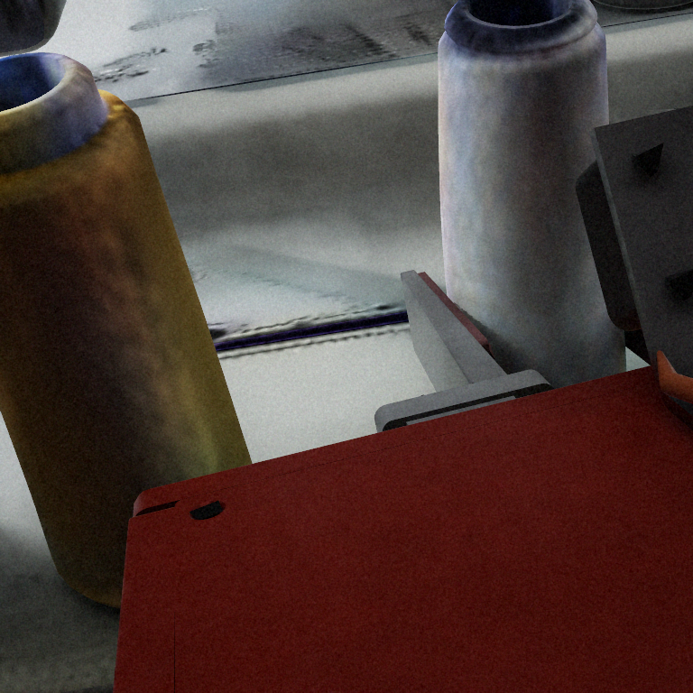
In camera coordinates, point [62, 169] has a depth of 6.6 inches.
The camera is separated from point [365, 12] by 18.7 inches.
The camera sees point [493, 114] at a depth of 7.3 inches.
From where the picture was taken, point [111, 310] is about 7.1 inches away.
The depth of point [371, 466] is 5.1 inches.
